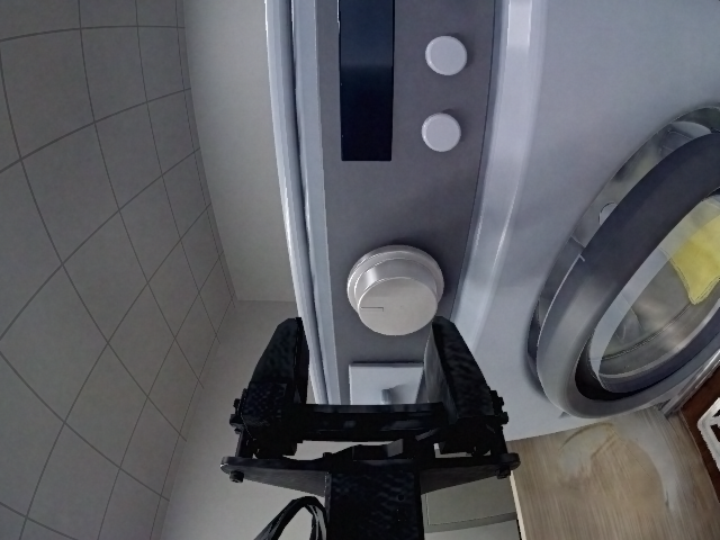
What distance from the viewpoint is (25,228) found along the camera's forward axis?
0.982 meters

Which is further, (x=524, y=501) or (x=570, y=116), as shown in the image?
(x=524, y=501)

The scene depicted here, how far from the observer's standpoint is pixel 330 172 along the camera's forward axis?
136 mm

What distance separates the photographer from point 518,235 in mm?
136

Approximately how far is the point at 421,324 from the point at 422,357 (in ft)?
0.180

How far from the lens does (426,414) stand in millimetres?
109

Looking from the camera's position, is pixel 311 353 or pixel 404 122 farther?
pixel 311 353

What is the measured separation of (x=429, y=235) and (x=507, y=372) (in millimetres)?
116

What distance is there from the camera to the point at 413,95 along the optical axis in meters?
0.116

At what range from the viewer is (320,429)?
10.2 centimetres

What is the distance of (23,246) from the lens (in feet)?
3.195

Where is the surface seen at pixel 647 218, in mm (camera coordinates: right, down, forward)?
(130, -23, 108)

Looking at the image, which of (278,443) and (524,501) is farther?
(524,501)

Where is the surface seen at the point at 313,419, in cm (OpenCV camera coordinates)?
(-1.7, 5.3, 10.8)

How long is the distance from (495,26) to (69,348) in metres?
2.090

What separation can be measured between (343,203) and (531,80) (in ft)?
0.311

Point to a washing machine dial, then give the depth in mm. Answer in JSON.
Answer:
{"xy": [379, 293], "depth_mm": 151}

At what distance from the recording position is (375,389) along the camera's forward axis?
224 millimetres
